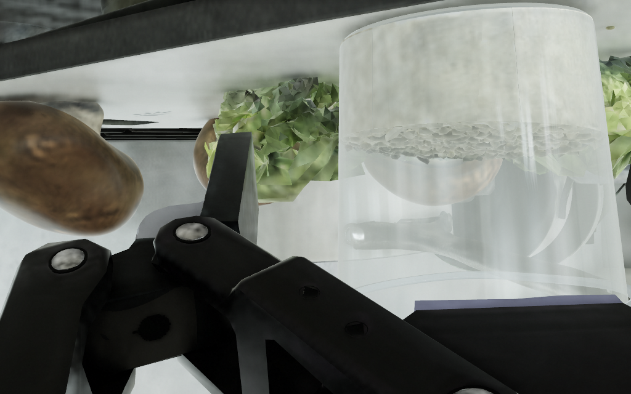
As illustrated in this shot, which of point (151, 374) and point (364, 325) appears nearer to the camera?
point (364, 325)

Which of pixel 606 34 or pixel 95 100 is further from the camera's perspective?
pixel 95 100

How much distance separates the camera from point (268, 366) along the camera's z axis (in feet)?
0.319

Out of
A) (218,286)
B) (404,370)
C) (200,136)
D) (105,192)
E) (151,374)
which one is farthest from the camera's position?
(151,374)

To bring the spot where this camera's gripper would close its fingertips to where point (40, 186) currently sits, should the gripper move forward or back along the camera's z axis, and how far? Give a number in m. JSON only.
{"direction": "forward", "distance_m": 0.052}

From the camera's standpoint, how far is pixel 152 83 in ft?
0.703

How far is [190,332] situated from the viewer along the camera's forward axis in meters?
0.119

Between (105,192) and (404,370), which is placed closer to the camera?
(404,370)

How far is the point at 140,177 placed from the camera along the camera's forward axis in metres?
0.246

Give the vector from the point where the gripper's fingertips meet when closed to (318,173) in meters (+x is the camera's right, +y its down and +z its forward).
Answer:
(-0.028, 0.007, 0.069)

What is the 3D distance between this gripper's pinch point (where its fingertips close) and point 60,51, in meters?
0.098

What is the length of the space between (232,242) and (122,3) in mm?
247

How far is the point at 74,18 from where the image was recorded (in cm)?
44.4

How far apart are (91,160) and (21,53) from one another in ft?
0.164

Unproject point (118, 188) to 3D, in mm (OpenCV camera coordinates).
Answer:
(-66, -3, 233)

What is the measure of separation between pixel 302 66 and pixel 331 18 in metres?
0.057

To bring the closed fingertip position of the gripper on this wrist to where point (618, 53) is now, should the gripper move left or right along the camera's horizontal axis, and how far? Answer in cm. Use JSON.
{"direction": "right", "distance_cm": 6.5}

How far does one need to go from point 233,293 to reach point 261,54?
0.097 meters

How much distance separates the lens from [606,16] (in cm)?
15.9

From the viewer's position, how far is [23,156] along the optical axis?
217mm

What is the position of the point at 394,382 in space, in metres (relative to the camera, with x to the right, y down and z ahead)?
(0.009, 0.021, 0.078)

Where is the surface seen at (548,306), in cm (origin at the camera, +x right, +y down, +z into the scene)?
(3.3, 1.6, 10.0)

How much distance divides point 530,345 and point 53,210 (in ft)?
0.589

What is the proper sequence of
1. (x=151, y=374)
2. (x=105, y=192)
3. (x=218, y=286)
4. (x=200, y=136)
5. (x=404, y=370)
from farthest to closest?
(x=151, y=374), (x=200, y=136), (x=105, y=192), (x=218, y=286), (x=404, y=370)

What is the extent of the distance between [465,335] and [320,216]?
1.377ft

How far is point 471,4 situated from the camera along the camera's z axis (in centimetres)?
13.9

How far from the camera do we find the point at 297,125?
0.684ft
